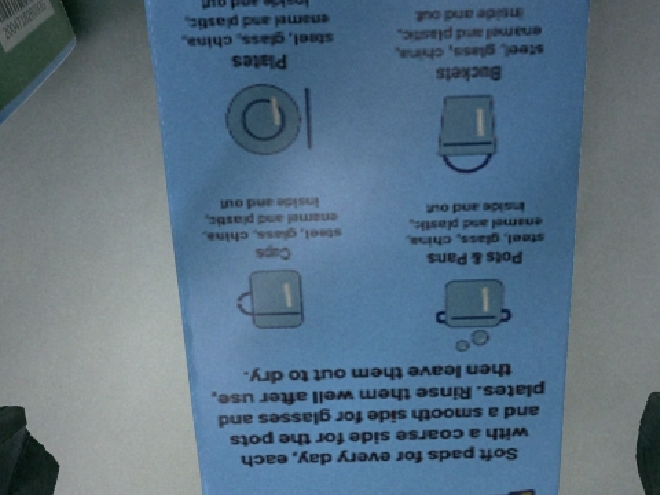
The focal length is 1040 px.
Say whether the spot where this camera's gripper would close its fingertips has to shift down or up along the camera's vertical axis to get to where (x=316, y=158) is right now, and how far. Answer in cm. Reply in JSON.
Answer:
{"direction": "up", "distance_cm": 3.3}

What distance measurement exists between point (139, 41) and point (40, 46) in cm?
3.0

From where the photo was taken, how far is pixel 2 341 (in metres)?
0.264

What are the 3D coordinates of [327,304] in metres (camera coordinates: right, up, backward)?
(0.000, -0.010, -0.185)

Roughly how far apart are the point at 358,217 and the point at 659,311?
0.113m

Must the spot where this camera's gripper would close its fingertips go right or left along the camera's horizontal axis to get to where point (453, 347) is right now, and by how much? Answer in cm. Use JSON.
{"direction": "right", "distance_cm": 2.0}

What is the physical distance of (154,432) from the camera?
0.275m

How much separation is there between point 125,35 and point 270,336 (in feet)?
0.276

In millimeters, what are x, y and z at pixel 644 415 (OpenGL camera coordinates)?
(44, -24, -145)

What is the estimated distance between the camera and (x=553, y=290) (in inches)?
7.20

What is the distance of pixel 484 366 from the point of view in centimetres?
19.0

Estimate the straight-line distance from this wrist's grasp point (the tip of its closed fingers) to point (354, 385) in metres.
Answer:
0.053

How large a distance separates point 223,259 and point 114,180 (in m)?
0.074

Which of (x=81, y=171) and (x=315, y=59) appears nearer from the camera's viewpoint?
(x=315, y=59)

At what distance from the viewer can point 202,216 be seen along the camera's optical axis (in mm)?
178

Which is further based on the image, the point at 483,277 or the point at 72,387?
the point at 72,387

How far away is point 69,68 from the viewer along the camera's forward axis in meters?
0.235

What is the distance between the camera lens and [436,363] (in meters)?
0.190

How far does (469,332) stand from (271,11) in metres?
0.067

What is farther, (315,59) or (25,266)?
(25,266)

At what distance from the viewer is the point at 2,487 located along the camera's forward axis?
0.131 metres

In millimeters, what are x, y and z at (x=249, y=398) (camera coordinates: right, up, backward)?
(-15, -28, -194)

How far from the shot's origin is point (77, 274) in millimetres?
256

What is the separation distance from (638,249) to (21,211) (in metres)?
0.149

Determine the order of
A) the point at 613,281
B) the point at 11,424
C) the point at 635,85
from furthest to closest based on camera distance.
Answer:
the point at 613,281 → the point at 635,85 → the point at 11,424

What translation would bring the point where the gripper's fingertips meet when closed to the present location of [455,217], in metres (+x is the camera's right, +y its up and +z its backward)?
(0.020, 0.024, -0.038)

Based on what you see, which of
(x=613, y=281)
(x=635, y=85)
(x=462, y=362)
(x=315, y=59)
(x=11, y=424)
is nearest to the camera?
(x=11, y=424)
